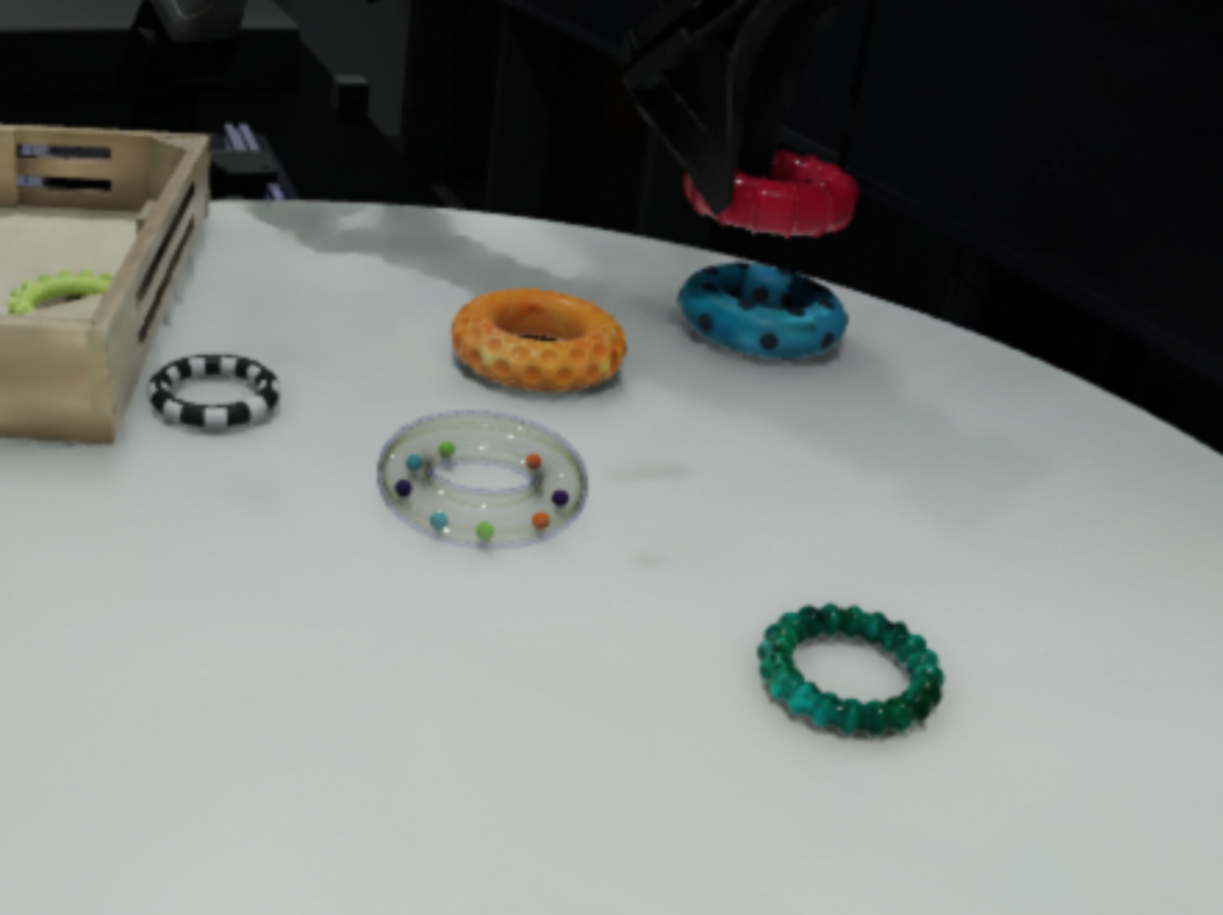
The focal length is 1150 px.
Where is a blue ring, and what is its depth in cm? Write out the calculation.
Pixel: (772, 323)
Edges: (677, 296), (845, 326)
Span in the image = sqrt((845 - 677)^2 + (326 - 296)^2) = 171 px
Actual span: about 9.6 cm
Depth = focal length * actual span / span in the image = 1150 * 9.6 / 171 = 64.6 cm
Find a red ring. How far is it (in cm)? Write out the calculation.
Pixel: (786, 195)
Edges: (684, 194), (856, 194)
Span in the image = 856 - 684 = 172 px
Actual span: about 9.2 cm
Depth = focal length * actual span / span in the image = 1150 * 9.2 / 172 = 61.5 cm
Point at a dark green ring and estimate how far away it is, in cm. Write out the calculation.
Pixel: (919, 689)
Edges: (762, 643), (942, 697)
Span in the image = sqrt((942 - 762)^2 + (697 - 643)^2) = 188 px
Actual span: about 6.3 cm
Depth = focal length * actual span / span in the image = 1150 * 6.3 / 188 = 38.5 cm
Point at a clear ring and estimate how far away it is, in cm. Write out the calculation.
Pixel: (431, 445)
Edges: (377, 479), (587, 479)
Span in the image = 587 - 377 = 210 px
Actual span: about 8.1 cm
Depth = focal length * actual span / span in the image = 1150 * 8.1 / 210 = 44.4 cm
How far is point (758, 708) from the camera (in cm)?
35.8
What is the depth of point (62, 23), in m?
1.332
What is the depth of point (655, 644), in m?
0.381
